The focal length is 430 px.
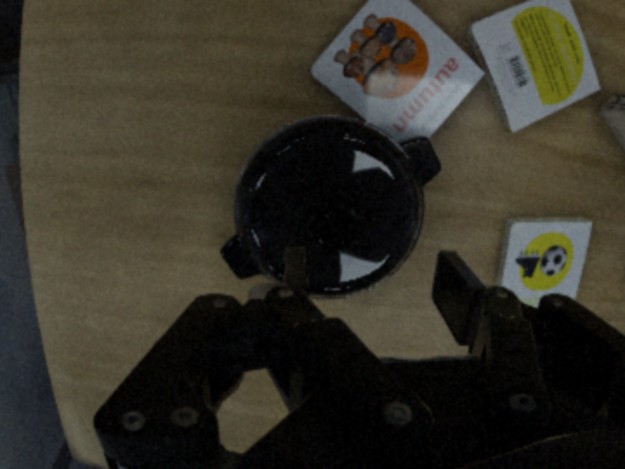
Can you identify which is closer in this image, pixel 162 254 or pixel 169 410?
pixel 169 410

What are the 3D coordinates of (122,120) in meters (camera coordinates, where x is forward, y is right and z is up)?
(0.312, -0.149, 0.091)

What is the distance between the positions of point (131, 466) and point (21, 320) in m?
1.13

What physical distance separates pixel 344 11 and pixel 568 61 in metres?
0.19

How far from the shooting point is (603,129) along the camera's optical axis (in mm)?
324

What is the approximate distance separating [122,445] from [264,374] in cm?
34.8

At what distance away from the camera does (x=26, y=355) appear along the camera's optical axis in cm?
92.7

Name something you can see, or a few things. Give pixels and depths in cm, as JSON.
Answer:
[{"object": "flat white book", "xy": [521, 80], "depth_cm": 29.8}]

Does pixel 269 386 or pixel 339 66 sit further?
pixel 269 386

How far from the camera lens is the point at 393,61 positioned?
29.2 centimetres

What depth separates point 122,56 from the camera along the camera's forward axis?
0.963ft

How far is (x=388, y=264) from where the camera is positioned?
284 millimetres

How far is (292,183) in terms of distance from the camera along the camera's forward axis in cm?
26.1

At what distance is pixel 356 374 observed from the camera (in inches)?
3.22

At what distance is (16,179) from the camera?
33.95 inches

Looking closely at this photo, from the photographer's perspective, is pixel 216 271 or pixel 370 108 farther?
pixel 216 271

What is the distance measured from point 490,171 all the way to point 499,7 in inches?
5.27

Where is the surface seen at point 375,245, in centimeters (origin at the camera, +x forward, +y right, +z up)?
(27.7, 4.1, -0.7)
